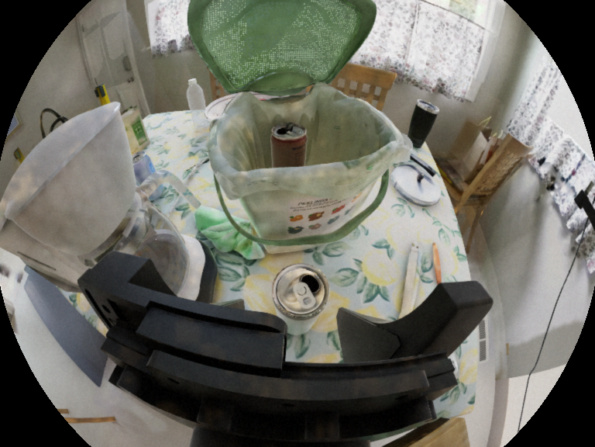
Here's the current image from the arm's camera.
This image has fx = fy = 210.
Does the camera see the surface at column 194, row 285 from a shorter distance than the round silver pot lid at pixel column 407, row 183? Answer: Yes.
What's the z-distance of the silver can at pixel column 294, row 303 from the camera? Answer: 187 millimeters.
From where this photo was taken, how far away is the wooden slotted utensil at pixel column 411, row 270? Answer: 361 millimeters.
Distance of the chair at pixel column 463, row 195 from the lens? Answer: 982 millimeters.
